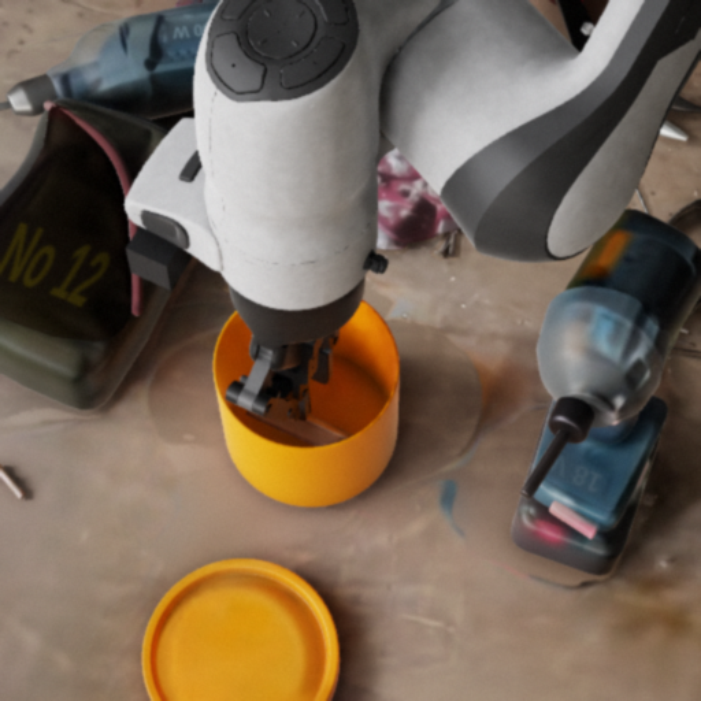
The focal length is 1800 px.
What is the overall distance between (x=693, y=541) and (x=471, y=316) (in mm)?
208

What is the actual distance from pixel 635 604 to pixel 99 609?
32.9 cm

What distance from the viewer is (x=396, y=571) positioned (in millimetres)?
1111

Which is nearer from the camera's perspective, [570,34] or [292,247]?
[292,247]

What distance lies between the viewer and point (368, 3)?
81.3 centimetres

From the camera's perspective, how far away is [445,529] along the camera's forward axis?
3.686 feet

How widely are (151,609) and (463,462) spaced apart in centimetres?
21.7

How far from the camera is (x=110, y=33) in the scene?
4.022ft

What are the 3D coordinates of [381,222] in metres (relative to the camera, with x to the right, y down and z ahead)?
(0.021, -0.086, 1.210)

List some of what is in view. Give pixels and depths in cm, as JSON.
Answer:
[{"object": "cordless impact driver", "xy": [637, 333], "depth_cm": 90.9}]

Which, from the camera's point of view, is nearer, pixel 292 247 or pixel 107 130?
pixel 292 247

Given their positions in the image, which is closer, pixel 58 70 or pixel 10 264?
pixel 10 264

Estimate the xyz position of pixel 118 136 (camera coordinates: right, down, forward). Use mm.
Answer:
(-154, -142, 1191)

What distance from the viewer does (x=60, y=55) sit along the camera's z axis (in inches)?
50.99

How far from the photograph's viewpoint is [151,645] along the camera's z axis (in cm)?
107.6

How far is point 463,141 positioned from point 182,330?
0.407 meters

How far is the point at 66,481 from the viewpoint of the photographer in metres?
1.142

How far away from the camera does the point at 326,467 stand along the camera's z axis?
3.530 ft
